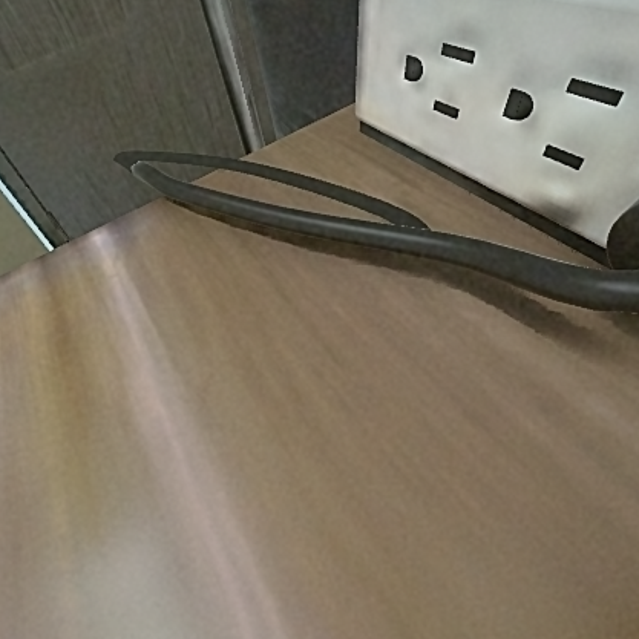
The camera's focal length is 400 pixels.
1. Please report the distance between the lens and the white power outlet box seen at (527,26).
[a] 15.1 centimeters
[b] 8.2 centimeters
b
2. the depth at the spot at (132,452)?
[a] 4.1 centimeters
[b] 1.2 centimeters
[c] 7.7 centimeters
[d] 2.2 centimeters
c
3. Report the point-to-point distance between the spot at (0,538) and the white power outlet box seen at (527,26).
[a] 23.2 centimeters
[b] 13.9 centimeters
b
4. What's the straight distance from the spot at (560,412) over to the spot at (132,452)?
[a] 7.9 centimeters
[b] 16.2 centimeters
[c] 3.9 centimeters
a
5. What distance separates the spot at (547,428) from the camera?
[a] 8.1 centimeters
[b] 16.0 centimeters
a
6. how far away is the spot at (127,367) from the camera in this shot
[a] 8.8 centimeters
[b] 4.1 centimeters
a
7. How far does the camera sit from the spot at (321,419)?
[a] 8.1 centimeters
[b] 3.8 centimeters
a
